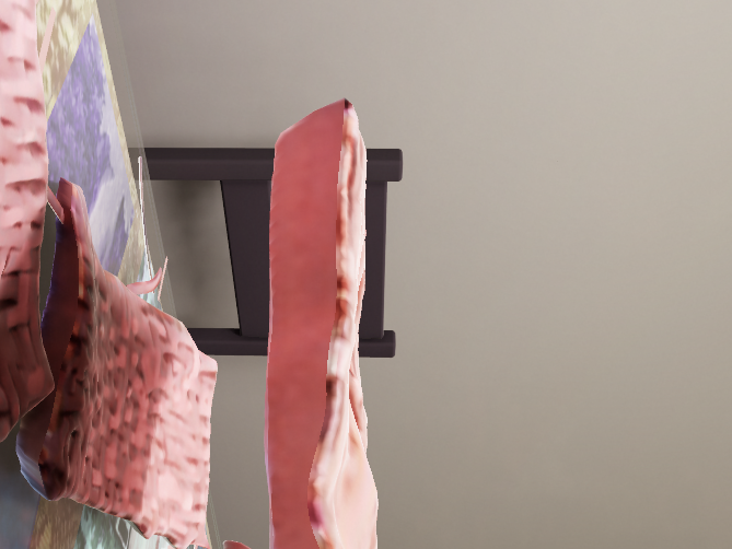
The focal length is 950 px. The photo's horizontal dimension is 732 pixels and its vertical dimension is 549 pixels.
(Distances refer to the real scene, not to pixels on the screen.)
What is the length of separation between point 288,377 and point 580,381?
1675mm

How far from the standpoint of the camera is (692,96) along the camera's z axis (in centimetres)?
135.5

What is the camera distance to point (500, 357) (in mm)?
1728

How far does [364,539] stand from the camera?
0.15 m

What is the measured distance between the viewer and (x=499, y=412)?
1838mm

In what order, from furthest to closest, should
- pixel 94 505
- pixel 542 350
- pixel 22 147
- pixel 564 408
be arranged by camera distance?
pixel 564 408, pixel 542 350, pixel 94 505, pixel 22 147

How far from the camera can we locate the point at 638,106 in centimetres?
136.6

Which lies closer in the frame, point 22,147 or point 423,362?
point 22,147

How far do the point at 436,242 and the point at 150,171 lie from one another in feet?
1.61

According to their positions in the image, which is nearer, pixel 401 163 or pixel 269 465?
pixel 269 465

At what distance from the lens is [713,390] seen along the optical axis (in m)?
1.78

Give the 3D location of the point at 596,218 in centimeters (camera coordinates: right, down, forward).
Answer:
(36.0, -8.7, 150.5)

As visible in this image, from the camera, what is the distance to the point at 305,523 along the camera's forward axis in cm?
14.2

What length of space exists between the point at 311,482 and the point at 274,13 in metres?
1.20

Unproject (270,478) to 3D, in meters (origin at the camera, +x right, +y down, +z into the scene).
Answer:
(-0.015, 0.033, 0.151)

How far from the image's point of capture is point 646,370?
1.75 meters

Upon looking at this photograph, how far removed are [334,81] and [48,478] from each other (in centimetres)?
111.3

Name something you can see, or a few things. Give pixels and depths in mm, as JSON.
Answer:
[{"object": "pink textured mat", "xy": [122, 393], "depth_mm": 370}]
